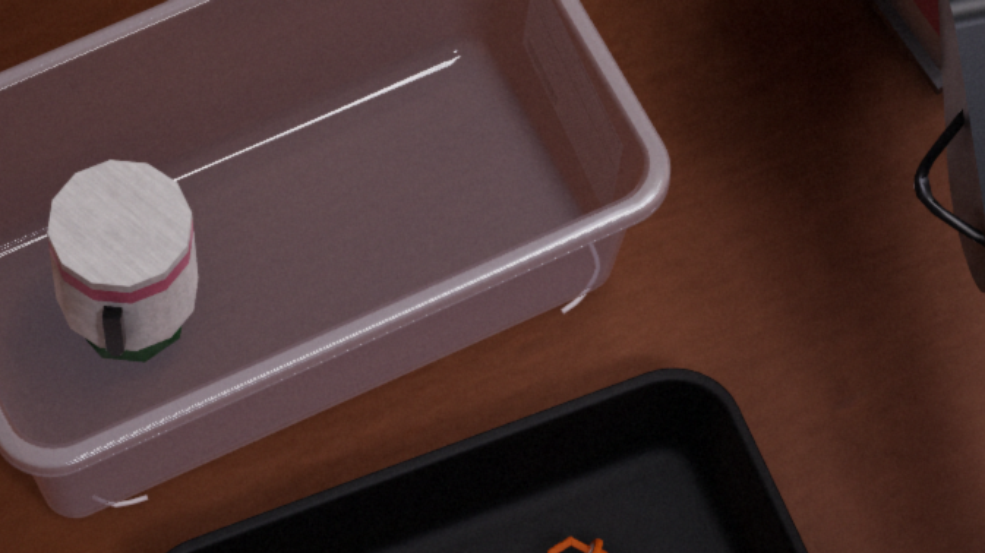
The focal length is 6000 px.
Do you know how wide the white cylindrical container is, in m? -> Around 0.06 meters across.
